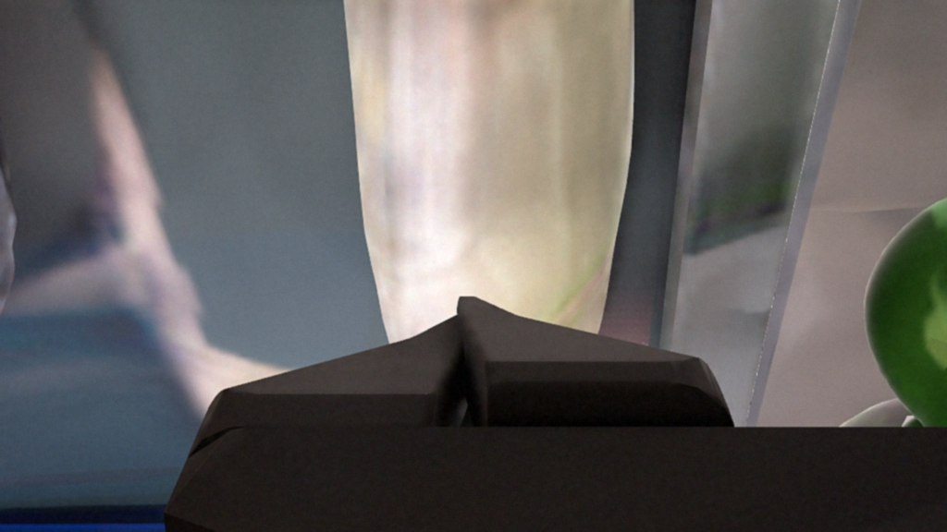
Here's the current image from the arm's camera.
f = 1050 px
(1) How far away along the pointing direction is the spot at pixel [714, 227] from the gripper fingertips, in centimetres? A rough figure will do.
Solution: 11
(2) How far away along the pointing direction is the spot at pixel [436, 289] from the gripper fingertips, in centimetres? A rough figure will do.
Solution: 7
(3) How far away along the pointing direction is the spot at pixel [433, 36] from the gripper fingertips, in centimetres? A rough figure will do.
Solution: 4
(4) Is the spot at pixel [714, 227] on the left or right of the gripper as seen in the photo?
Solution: right
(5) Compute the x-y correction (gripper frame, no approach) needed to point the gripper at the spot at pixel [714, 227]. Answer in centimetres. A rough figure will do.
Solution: 6 right, 2 down
